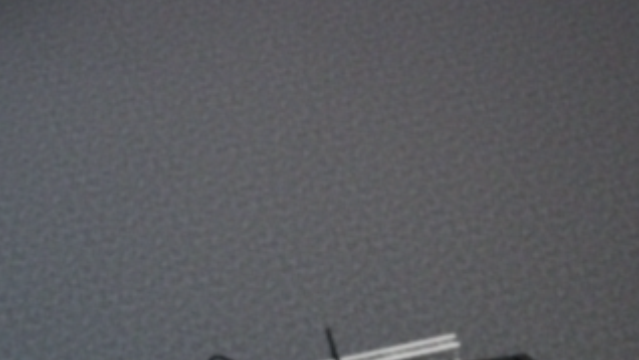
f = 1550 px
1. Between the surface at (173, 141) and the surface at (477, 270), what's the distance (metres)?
0.66 m
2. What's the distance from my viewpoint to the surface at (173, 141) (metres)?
2.99 m
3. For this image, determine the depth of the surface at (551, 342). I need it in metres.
2.60 m
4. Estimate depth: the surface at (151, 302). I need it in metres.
2.66 m
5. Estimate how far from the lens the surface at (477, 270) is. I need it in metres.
2.73 m
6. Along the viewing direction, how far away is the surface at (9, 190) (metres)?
2.88 m
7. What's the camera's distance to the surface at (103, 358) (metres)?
2.56 m
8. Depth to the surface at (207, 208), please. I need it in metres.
2.84 m
